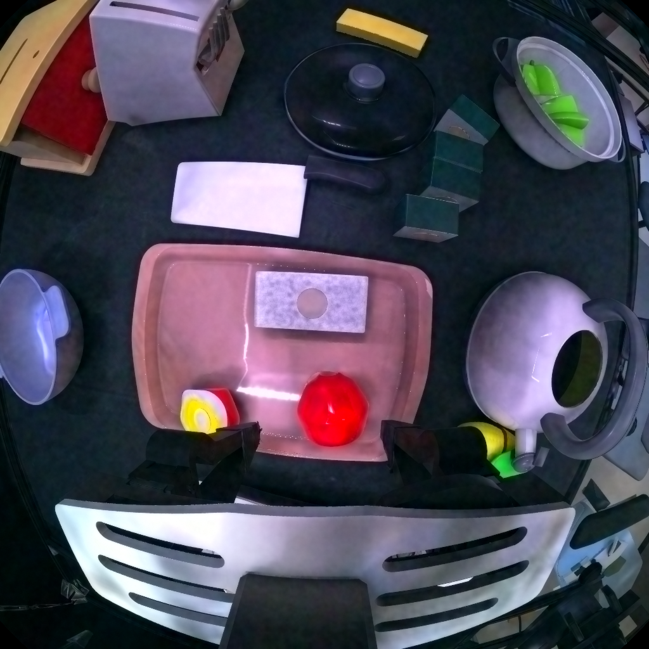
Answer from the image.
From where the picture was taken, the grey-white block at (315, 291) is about 18.7 cm away.
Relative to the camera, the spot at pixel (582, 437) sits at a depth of 22.6 cm.
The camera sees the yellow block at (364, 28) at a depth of 16.8 cm.
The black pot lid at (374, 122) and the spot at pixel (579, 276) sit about 22.2 cm from each other.
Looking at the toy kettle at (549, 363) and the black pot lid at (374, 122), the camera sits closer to the toy kettle.
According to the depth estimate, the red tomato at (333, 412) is 19.5 cm from the camera.
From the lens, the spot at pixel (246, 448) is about 14.4 cm away.
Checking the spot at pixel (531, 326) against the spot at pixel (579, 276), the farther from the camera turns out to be the spot at pixel (579, 276).
